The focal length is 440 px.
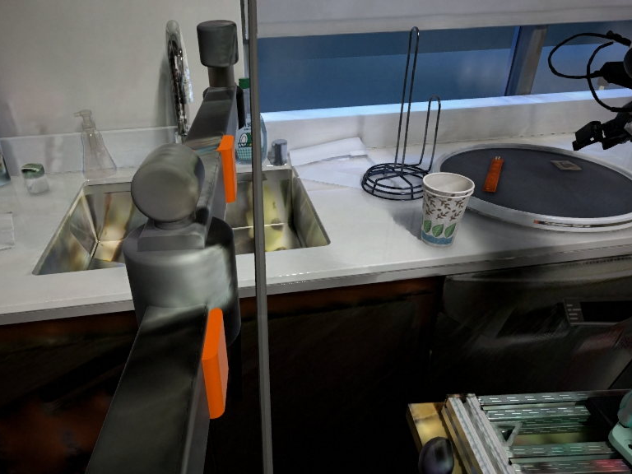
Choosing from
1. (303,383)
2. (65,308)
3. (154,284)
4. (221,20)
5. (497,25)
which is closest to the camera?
(154,284)

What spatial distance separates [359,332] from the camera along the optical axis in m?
0.906

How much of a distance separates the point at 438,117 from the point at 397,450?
82.4 centimetres

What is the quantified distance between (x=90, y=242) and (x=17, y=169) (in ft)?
0.913

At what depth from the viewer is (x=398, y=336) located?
0.938 meters

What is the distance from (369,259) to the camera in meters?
0.818

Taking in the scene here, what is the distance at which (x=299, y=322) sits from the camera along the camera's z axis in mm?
858

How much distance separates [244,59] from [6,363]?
3.059ft

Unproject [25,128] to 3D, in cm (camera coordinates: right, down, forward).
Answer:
(-76.4, -28.5, 109.6)

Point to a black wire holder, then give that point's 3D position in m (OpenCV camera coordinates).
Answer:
(422,172), at (0.250, -0.153, 1.076)

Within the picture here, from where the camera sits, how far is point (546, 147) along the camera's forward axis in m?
1.257

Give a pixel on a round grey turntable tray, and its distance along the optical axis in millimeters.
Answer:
(530, 195), 1018 millimeters

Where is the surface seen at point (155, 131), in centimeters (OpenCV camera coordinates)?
(-43.6, -28.6, 115.9)

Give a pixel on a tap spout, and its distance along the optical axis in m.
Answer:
(175,58), 0.881 m

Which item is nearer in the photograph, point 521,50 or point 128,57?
point 128,57

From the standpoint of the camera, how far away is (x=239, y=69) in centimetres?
115.3

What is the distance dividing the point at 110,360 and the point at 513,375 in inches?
34.82

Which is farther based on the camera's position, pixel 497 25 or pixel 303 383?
pixel 497 25

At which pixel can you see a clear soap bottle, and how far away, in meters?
(99,160), 1.106 meters

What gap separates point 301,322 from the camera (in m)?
0.861

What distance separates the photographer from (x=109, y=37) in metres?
1.042
